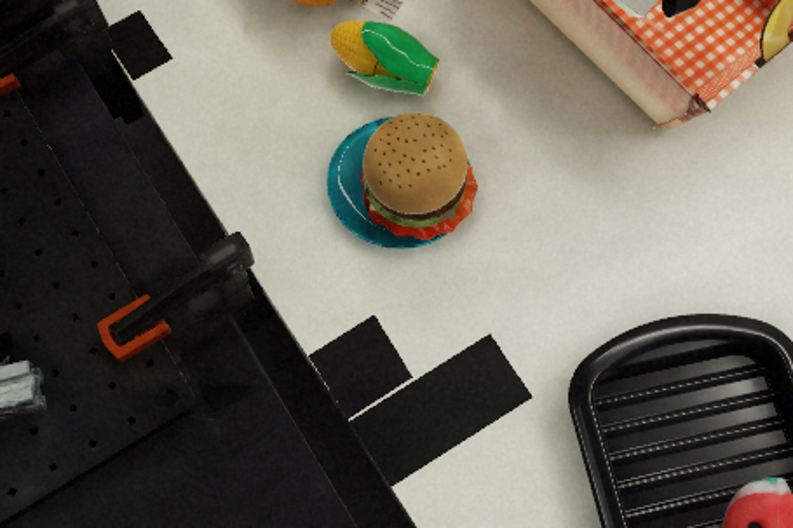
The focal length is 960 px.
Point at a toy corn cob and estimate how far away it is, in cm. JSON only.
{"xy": [394, 67], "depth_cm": 65.6}
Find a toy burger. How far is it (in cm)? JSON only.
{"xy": [417, 189], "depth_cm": 59.3}
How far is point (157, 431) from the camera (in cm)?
58.0
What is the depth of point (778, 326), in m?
0.64
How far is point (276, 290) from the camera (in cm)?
63.2
